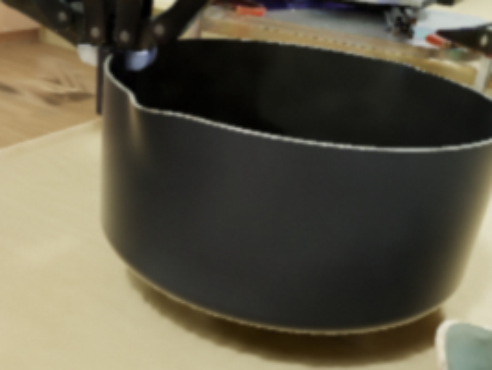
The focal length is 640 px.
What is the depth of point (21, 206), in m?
0.418
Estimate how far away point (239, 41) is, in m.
0.415
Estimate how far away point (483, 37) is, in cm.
70.7
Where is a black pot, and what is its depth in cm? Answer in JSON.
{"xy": [387, 195], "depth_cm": 24.8}
